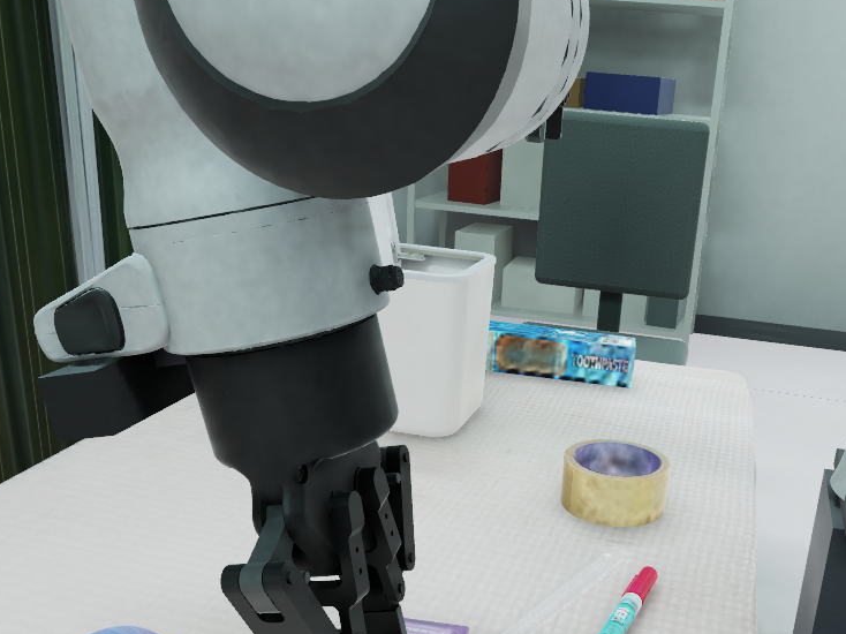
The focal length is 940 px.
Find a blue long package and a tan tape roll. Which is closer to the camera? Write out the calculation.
Blue long package: pixel (603, 367), depth ≈ 113.2 cm
Tan tape roll: pixel (642, 472), depth ≈ 84.2 cm
Depths: 84.2 < 113.2
Closer: tan tape roll
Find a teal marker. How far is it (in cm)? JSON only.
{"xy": [619, 625], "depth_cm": 61.7}
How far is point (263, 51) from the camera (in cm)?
20.8
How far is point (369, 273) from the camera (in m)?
0.35
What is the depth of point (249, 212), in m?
0.32
